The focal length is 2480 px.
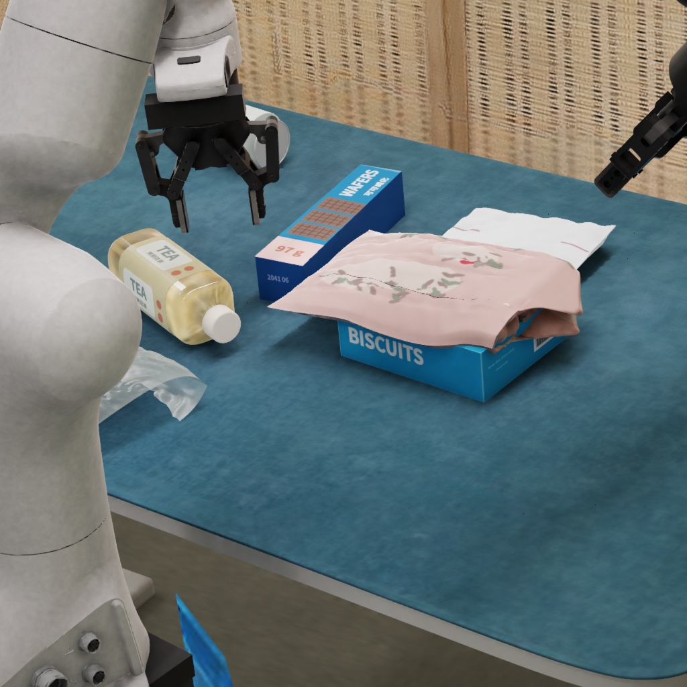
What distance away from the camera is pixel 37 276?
67.80 inches

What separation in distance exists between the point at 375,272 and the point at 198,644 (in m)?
0.396

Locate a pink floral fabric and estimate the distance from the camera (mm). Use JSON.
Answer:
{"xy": [508, 282], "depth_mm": 2295}

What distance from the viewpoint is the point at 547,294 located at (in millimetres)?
2293

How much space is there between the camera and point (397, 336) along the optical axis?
7.553ft

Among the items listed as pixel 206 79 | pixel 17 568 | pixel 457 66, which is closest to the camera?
pixel 17 568

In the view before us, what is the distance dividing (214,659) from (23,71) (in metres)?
0.669

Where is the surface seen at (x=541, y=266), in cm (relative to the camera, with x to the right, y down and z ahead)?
(18.4, -7.2, 231.7)

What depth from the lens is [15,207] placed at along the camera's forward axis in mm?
1806

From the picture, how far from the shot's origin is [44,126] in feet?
5.702

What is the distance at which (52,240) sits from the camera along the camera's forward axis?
5.795ft

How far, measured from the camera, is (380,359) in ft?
7.693

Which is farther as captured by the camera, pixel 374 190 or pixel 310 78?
pixel 310 78

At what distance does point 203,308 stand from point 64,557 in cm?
56.1

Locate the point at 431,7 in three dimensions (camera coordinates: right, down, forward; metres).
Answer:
(0.110, -0.424, 3.130)

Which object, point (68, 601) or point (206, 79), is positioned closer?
point (68, 601)

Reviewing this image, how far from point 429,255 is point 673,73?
38.7 cm

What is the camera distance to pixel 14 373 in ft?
5.684
